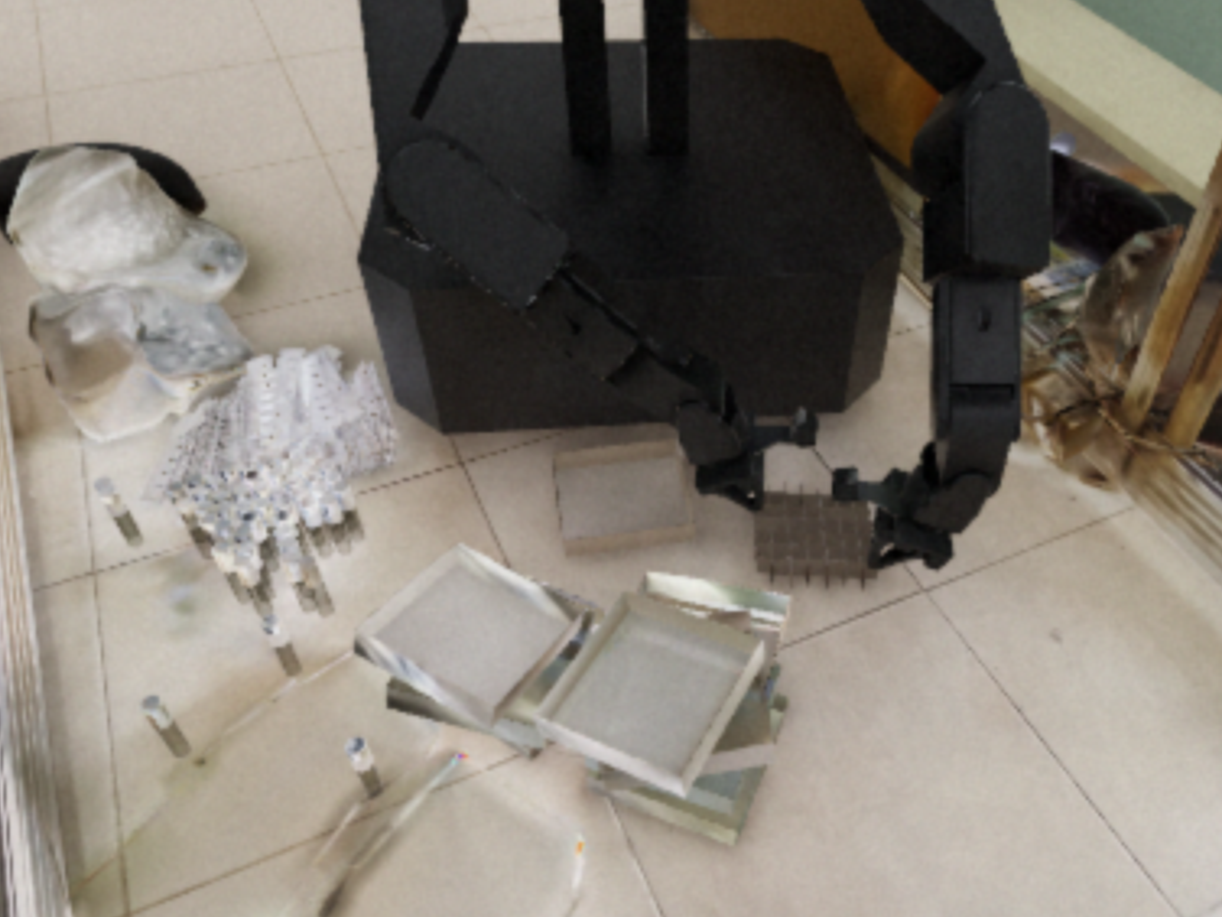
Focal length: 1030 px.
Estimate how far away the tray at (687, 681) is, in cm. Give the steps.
Real size ≈ 14.8 cm
Edges: (575, 653), (727, 719)
Size in the image = √((727 - 575)² + (719 - 653)²) = 166 px
Distance from the camera = focal length × real size / size in the image = 1030 × 14.8 / 166 = 91.8 cm
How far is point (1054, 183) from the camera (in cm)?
142.9
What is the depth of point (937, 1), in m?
0.931
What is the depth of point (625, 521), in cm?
118.9
